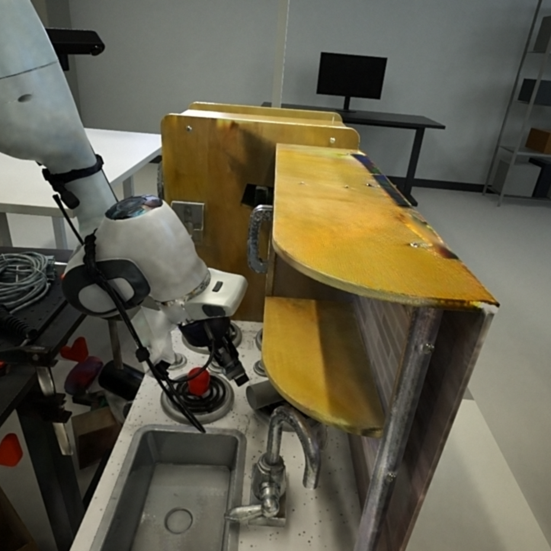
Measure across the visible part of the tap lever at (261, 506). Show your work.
Actual size ~ 6.7 cm
Edges: (234, 523), (279, 496)
Size in the image = sqrt((279 - 234)**2 + (523 - 496)**2) = 52 px
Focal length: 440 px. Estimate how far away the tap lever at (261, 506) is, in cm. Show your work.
Distance from the camera = focal length * actual size / size in the image = 440 * 6.7 / 52 = 56.7 cm
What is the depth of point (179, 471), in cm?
75.1
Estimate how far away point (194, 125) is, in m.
0.867
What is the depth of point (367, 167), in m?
0.736
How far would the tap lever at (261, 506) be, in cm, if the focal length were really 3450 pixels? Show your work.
Distance from the camera = focal length * actual size / size in the image = 3450 * 6.7 / 52 = 444.5 cm
